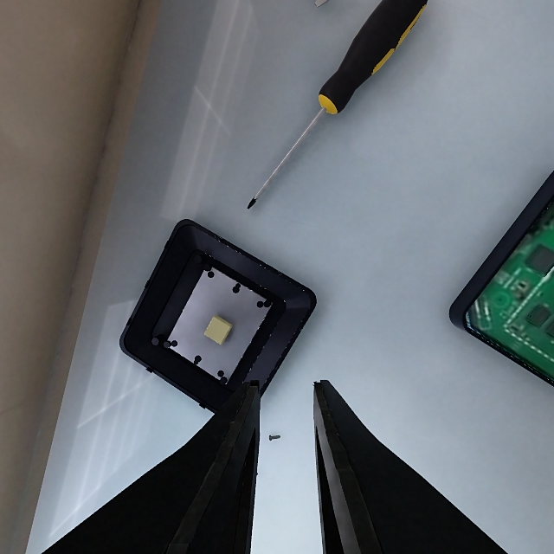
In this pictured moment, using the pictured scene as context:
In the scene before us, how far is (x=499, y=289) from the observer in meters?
0.158

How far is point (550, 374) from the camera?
0.157 m

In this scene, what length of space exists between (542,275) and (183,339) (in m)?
0.221

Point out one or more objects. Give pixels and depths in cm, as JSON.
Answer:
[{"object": "black square electronics", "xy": [181, 327], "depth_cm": 19.1}, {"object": "yellow black screwdriver", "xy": [363, 66], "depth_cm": 15.3}]

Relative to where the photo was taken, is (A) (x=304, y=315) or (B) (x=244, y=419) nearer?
(B) (x=244, y=419)

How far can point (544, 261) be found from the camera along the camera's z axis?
0.153m

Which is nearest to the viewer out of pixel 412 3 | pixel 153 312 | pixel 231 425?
pixel 231 425

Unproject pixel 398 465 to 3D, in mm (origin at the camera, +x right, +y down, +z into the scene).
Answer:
(21, 32, 46)

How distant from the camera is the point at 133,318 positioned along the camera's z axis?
0.634 feet

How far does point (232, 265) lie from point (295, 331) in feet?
0.200

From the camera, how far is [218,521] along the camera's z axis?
4.4 cm

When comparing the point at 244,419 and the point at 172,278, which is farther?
the point at 172,278

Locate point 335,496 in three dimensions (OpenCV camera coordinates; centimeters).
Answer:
(1.0, 3.8, 4.7)

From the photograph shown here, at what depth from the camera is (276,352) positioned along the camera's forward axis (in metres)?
0.181

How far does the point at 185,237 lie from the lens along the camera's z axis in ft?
0.613

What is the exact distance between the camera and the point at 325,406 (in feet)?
0.227

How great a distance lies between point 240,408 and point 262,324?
116 millimetres

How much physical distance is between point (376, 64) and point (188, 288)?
179mm
